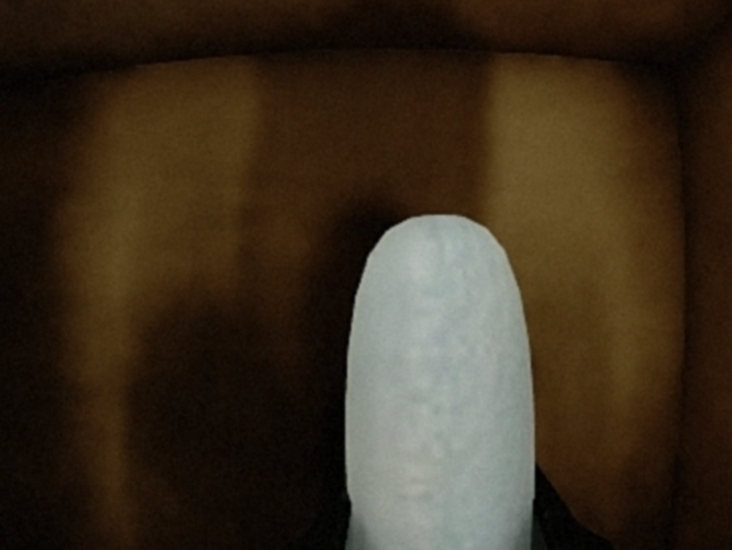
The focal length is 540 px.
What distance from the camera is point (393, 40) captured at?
6.89 inches

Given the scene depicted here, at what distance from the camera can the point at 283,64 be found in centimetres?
18.5

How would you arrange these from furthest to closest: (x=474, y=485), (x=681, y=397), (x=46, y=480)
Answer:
(x=46, y=480) > (x=681, y=397) > (x=474, y=485)

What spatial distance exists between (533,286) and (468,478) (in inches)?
3.80

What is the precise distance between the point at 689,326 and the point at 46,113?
26.4cm

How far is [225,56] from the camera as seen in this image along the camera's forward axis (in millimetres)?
188

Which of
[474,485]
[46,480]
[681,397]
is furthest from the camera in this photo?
[46,480]

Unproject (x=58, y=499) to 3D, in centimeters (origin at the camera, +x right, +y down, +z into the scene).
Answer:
(-13.0, 9.2, 18.6)

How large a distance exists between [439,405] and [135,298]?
0.14 metres

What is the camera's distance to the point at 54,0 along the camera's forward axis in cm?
13.6

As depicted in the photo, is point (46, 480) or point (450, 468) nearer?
point (450, 468)

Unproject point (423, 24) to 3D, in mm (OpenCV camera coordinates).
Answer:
(17, -82, 162)

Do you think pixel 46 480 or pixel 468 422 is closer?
pixel 468 422

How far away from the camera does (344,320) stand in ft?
0.58

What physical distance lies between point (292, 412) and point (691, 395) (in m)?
0.14

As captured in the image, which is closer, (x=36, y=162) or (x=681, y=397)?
(x=681, y=397)

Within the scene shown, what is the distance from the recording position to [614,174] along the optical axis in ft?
0.56

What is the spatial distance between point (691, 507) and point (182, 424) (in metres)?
0.18

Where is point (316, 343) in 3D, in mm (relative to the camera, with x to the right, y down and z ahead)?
(-17, 23, 179)

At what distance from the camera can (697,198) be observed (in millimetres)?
157

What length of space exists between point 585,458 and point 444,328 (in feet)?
0.36

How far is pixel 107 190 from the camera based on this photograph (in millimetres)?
190

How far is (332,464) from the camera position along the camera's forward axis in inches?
6.93
